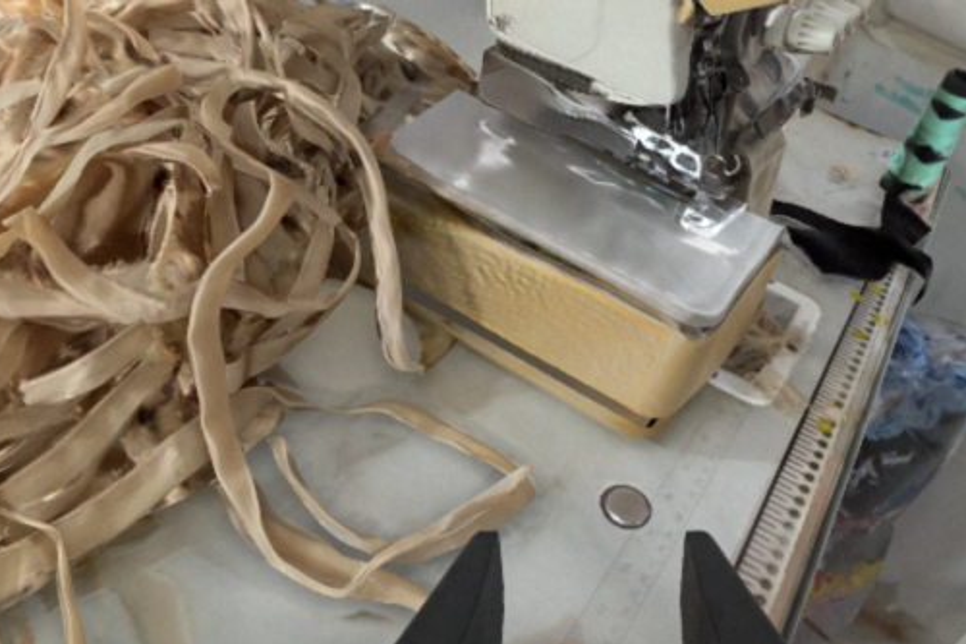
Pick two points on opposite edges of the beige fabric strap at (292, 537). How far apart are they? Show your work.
Physical size ≈ 4.6 cm
Edge pixels: (261, 514), (351, 582)
Size in the image = √((351 - 261)² + (582 - 514)²) = 113 px
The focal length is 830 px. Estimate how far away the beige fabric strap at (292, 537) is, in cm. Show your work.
Depth = focal length × physical size / size in the image = 830 × 4.6 / 113 = 33.8 cm
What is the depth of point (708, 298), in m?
0.378
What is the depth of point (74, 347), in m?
0.318
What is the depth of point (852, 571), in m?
0.872
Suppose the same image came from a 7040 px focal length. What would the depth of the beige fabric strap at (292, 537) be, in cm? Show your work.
Depth = focal length × physical size / size in the image = 7040 × 4.6 / 113 = 286.6 cm
